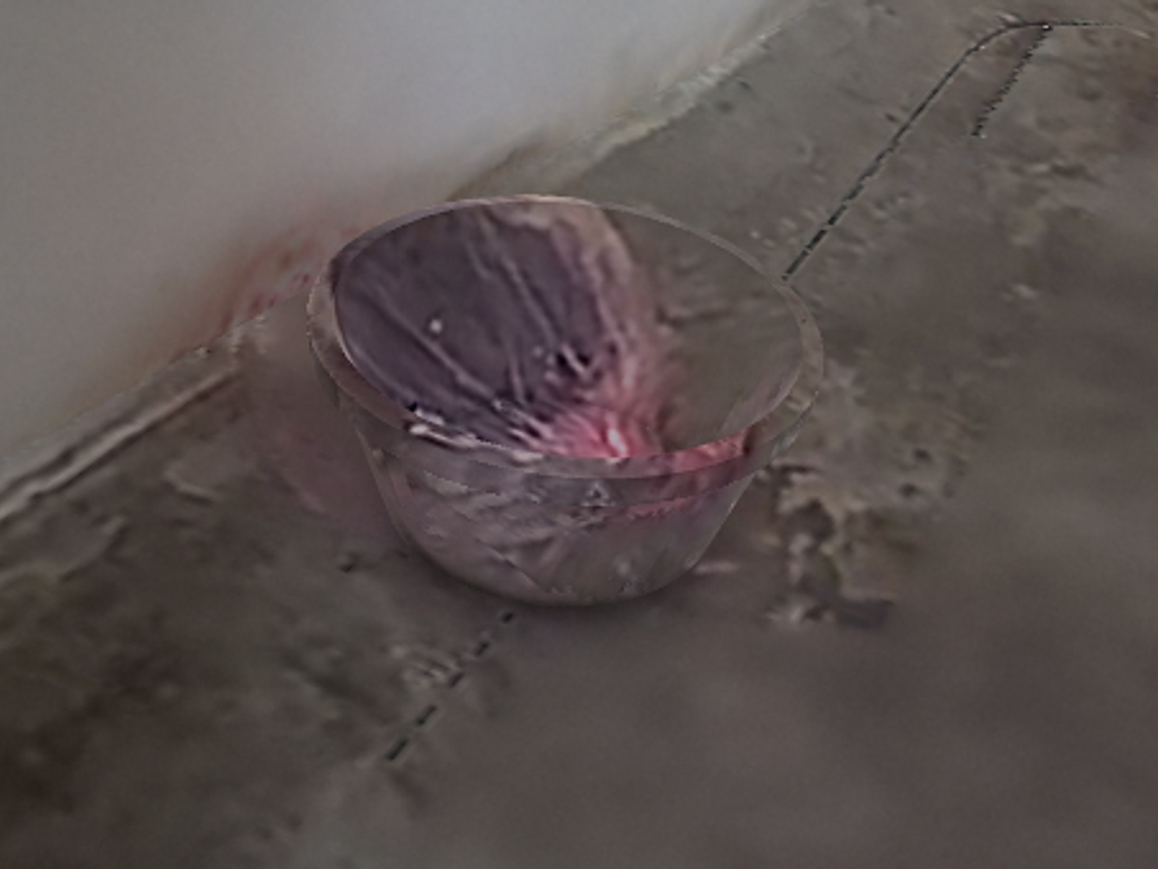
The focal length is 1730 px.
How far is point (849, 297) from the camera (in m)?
0.802
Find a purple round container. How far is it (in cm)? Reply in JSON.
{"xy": [540, 325], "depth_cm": 68.6}
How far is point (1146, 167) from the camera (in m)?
0.951
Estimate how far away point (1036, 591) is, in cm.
65.0
